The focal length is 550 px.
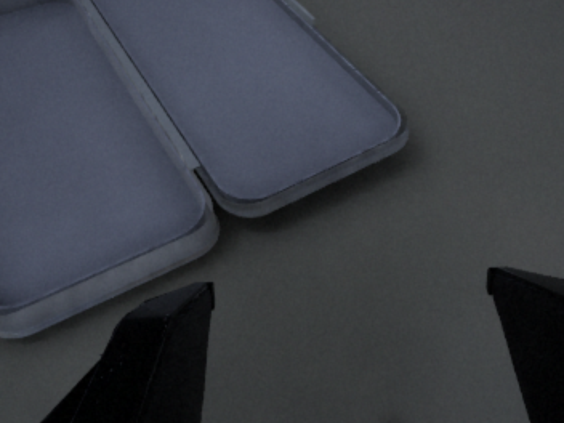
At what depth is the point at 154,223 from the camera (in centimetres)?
21.8

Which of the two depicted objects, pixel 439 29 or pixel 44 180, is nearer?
pixel 44 180

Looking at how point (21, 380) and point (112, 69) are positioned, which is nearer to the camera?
point (21, 380)

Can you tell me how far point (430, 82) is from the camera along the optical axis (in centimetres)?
27.3

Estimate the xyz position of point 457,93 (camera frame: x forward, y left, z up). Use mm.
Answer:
(267, -87, 58)

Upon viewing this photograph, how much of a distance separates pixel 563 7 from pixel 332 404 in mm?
274

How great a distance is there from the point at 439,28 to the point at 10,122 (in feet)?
0.740

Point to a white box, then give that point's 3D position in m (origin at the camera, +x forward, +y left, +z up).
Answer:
(37,136), at (0.252, 0.108, 0.033)

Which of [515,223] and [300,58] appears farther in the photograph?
[300,58]

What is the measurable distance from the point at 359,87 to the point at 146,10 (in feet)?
0.426

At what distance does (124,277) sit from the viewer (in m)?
0.194

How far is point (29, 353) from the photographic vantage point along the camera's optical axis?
18.7 cm

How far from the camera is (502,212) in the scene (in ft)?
0.711

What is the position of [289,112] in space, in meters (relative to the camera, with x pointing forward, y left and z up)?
(0.245, -0.004, 0.044)

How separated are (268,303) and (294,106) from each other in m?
0.096

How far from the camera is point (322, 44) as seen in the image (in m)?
0.264

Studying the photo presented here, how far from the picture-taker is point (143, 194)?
0.748ft

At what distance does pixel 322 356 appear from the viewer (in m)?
0.180
